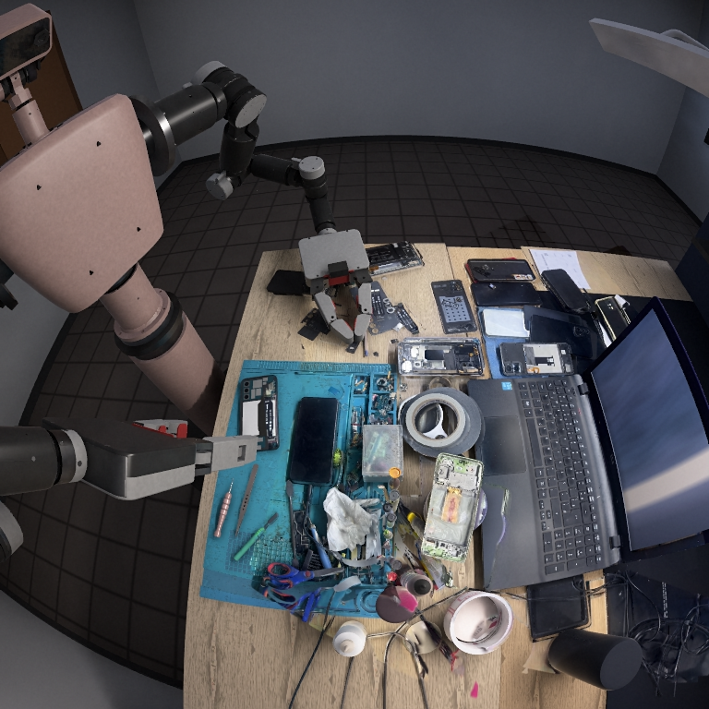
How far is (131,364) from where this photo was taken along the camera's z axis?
1.700 meters

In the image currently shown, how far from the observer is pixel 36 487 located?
6.67 inches

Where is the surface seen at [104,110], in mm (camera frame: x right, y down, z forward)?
(-339, -332, 302)

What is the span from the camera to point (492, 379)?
63.1cm

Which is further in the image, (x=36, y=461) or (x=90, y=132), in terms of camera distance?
(x=90, y=132)

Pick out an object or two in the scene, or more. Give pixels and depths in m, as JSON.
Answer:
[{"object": "black laptop", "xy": [611, 474], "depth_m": 0.479}, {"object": "black tablet", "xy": [551, 616], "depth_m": 0.385}, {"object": "phone chassis", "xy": [464, 350], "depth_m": 0.671}, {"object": "phone back cover", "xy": [450, 321], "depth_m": 0.741}, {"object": "black round speaker", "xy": [602, 658], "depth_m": 0.231}, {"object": "blue silicone mat", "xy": [219, 568], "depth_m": 0.477}]

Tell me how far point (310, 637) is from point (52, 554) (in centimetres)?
168.3

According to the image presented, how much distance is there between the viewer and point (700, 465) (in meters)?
0.288

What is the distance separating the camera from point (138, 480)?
0.232 meters

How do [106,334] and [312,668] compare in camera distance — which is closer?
[312,668]

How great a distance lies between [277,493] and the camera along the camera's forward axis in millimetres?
553

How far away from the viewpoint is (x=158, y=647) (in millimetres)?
883

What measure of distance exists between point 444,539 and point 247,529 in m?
0.320

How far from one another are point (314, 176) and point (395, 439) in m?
0.606

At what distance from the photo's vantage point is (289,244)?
2.172 metres

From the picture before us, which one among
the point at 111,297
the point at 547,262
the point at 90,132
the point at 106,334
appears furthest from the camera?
the point at 106,334

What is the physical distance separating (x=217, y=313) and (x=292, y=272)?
1184 mm

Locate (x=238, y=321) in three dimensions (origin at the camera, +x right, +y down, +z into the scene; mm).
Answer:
(-628, -178, 1811)
